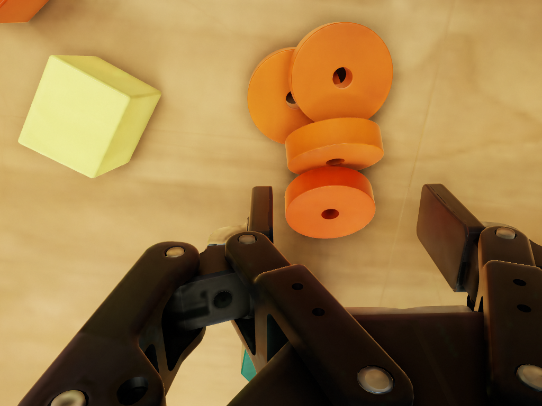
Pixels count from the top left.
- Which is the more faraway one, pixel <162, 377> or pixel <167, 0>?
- Pixel <167, 0>
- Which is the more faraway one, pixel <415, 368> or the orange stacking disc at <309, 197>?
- The orange stacking disc at <309, 197>
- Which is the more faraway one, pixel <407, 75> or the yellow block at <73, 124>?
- Pixel <407, 75>
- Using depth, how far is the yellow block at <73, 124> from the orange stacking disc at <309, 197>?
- 3.5 inches
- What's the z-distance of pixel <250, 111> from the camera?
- 6.8 inches
